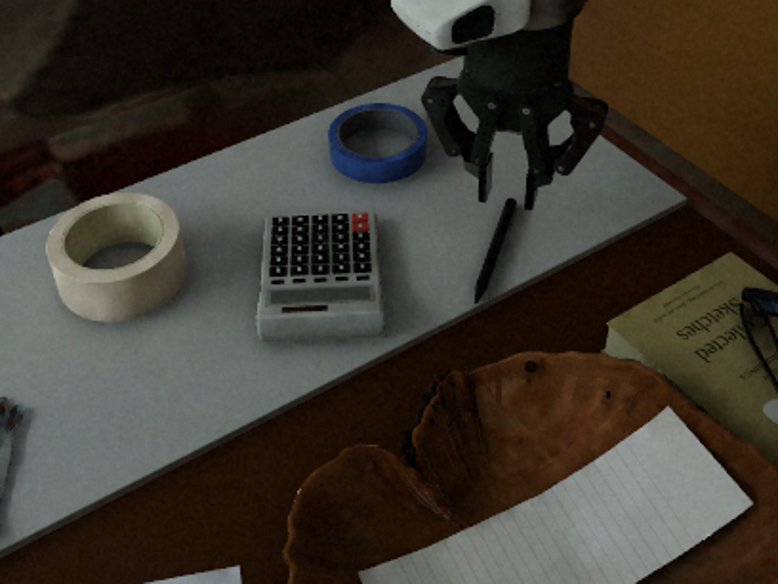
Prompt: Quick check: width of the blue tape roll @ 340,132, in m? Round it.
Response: Around 0.09 meters

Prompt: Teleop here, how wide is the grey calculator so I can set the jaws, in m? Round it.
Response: Around 0.10 meters

